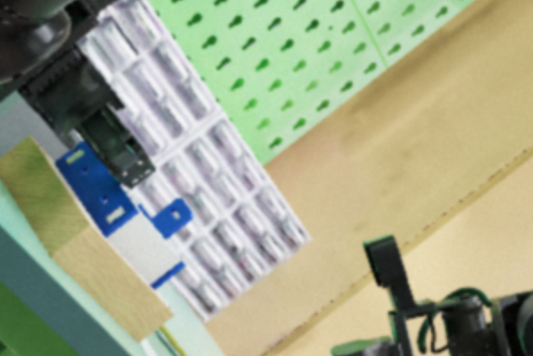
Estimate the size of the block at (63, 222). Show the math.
True span ~ 19.2 cm
Edges: (7, 153), (152, 332)
Span in pixels = sqrt((152 - 7)**2 + (332 - 153)**2) = 230 px
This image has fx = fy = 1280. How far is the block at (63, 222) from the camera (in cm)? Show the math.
Depth = focal length * true span / span in pixels = 1280 * 19.2 / 230 = 106.9 cm
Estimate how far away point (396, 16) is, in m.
2.090
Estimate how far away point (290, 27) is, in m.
2.000
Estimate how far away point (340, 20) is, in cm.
203.9
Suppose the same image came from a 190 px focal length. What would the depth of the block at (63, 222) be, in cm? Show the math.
Depth = focal length * true span / span in pixels = 190 * 19.2 / 230 = 15.9 cm
